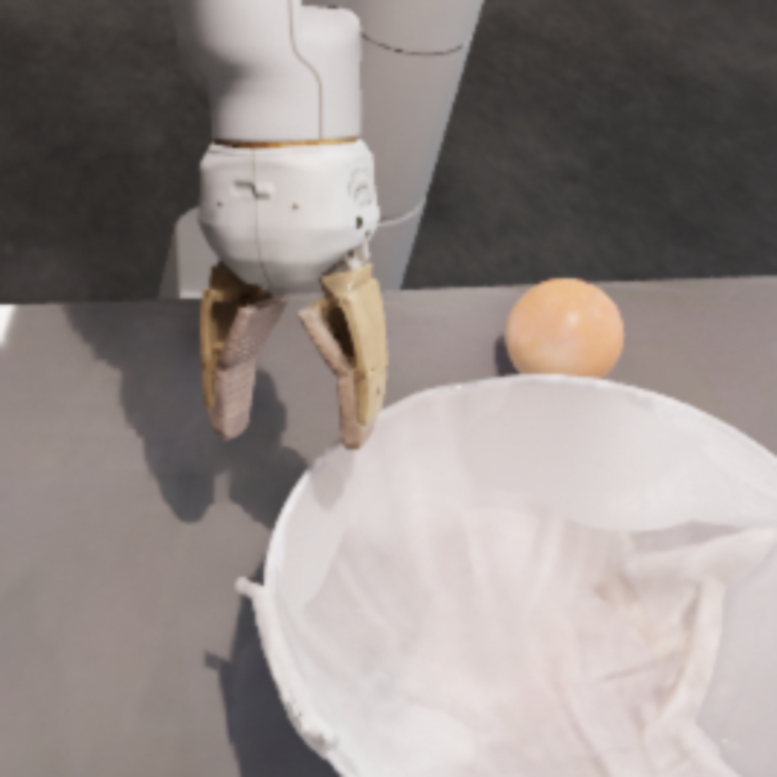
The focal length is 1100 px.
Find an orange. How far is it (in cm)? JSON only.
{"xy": [537, 340], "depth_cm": 80.0}
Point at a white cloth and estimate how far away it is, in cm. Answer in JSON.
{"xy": [601, 752], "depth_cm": 61.8}
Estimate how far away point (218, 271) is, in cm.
61.8
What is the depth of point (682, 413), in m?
0.67
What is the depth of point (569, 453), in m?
0.71
